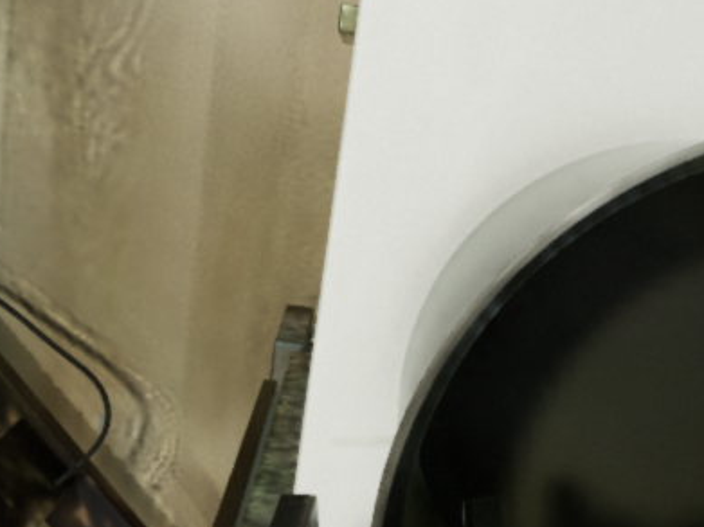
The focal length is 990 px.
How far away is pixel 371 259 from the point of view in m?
0.277

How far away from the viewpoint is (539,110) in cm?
27.0

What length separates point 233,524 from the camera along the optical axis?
23.53 inches

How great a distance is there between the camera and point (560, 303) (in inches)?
10.82

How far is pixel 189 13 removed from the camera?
1.158 m

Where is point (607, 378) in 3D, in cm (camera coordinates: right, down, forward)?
(7.4, 3.3, 27.9)

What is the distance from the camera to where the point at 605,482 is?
28.4 cm

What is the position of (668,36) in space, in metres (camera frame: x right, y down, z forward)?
(0.086, -0.062, 0.266)

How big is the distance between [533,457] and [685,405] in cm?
4.7

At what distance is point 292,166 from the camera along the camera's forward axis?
3.890 feet

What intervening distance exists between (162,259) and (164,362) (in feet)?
0.418

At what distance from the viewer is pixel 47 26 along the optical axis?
1.162 metres

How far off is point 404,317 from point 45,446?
36.06 inches

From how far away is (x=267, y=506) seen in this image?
0.616 metres

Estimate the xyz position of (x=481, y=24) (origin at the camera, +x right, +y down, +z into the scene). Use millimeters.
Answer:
(35, -64, 266)
